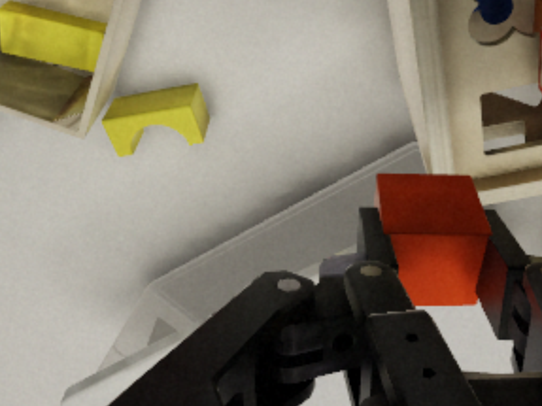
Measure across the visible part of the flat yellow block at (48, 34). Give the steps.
Physical size ≈ 3.1 cm
Edge pixels: (42, 60), (54, 11)
Size in pixels = √((54 - 42)² + (60 - 11)²) = 50 px
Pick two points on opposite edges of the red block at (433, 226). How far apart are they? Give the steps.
Physical size ≈ 4.0 cm
Edge pixels: (433, 174), (433, 305)
Size in pixels = 305 - 174 = 131 px
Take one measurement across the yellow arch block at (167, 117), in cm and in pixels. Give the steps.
Physical size ≈ 6.6 cm
Edge pixels: (106, 128), (207, 111)
Size in pixels = √((207 - 106)² + (128 - 111)²) = 102 px
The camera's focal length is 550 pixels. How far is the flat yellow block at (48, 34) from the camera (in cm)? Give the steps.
Distance = focal length · physical size / size in pixels = 550 · 3.1 / 50 = 34.1 cm
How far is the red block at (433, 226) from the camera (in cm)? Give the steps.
Distance = focal length · physical size / size in pixels = 550 · 4.0 / 131 = 16.8 cm
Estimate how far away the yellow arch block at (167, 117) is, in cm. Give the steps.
Distance = focal length · physical size / size in pixels = 550 · 6.6 / 102 = 35.6 cm
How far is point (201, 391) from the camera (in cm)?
8.6
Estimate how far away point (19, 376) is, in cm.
56.0
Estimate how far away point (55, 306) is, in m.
0.503
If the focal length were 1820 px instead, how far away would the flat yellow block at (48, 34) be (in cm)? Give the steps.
Distance = focal length · physical size / size in pixels = 1820 · 3.1 / 50 = 112.8 cm
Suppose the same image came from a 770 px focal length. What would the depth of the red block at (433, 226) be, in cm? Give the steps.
Distance = focal length · physical size / size in pixels = 770 · 4.0 / 131 = 23.5 cm
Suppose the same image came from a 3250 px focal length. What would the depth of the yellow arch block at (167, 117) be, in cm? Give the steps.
Distance = focal length · physical size / size in pixels = 3250 · 6.6 / 102 = 210.3 cm
